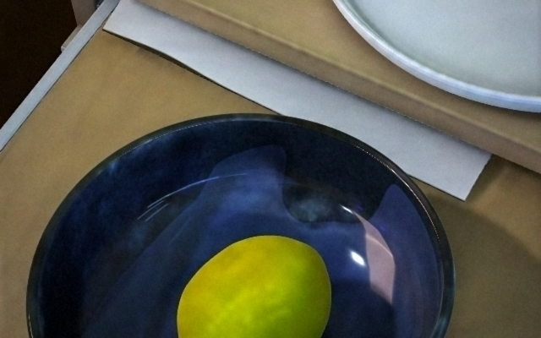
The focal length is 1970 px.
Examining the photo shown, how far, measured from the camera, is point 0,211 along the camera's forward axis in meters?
0.990

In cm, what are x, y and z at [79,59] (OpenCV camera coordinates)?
(-10.1, -5.8, 104.2)

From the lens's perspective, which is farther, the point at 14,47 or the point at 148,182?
the point at 14,47

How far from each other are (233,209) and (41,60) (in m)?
0.330

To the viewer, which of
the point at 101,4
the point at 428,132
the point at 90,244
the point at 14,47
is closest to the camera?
the point at 90,244

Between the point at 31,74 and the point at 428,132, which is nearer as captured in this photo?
the point at 428,132

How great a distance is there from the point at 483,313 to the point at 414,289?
43 millimetres

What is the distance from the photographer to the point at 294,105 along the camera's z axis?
1.009m

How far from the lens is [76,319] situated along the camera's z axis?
3.005 ft

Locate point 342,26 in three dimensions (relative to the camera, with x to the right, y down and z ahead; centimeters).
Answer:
(3.7, -7.2, 99.4)

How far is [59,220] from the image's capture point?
90.1 cm

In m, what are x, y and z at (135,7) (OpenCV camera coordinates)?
(-0.072, -0.086, 1.049)

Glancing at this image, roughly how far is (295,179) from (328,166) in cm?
2.0

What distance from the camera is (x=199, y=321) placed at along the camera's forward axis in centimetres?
87.1

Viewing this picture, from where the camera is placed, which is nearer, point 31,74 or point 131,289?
point 131,289

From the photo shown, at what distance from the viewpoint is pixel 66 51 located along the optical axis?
1046mm

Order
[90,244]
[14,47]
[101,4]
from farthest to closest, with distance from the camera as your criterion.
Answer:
1. [14,47]
2. [101,4]
3. [90,244]

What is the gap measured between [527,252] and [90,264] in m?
0.211

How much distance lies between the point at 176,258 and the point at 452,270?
0.146 meters

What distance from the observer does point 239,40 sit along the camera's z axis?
1.014 m

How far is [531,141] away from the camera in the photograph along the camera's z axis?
0.945 metres

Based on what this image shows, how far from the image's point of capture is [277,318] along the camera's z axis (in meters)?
0.867

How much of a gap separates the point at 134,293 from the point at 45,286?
5.9cm
